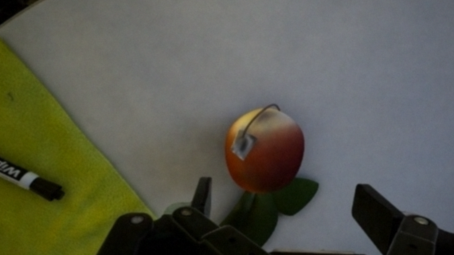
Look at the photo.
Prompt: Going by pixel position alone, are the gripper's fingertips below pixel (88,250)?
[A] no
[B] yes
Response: A

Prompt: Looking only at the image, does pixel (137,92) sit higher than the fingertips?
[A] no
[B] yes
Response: B

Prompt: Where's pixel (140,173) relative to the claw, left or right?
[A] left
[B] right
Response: A

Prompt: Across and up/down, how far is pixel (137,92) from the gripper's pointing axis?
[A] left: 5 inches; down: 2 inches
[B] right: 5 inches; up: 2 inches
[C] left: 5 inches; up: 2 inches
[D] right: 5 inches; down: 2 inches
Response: C

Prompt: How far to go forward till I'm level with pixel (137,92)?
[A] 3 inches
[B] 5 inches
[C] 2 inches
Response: B

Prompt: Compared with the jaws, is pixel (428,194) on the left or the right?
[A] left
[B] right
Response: B

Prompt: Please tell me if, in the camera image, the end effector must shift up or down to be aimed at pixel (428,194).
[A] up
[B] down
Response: B

